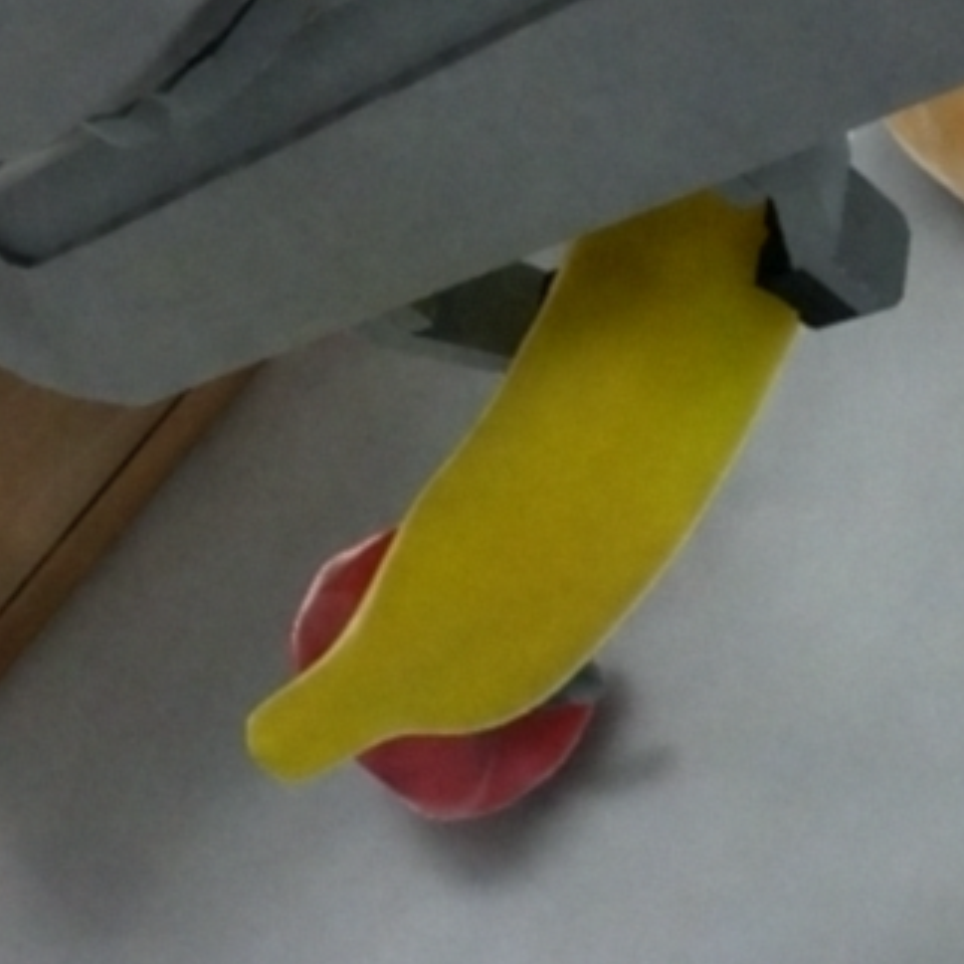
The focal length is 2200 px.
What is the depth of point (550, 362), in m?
0.326
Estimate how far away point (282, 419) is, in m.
0.733
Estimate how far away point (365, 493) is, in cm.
66.8
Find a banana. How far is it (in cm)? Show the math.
Pixel: (643, 398)
Opposite edges: (460, 446), (657, 578)
Size in pixels = sqrt((657 - 460)**2 + (578 - 446)**2) = 237 px
Actual size ~ 3.6 cm
Distance = focal length * actual size / size in pixels = 2200 * 3.6 / 237 = 33.4 cm
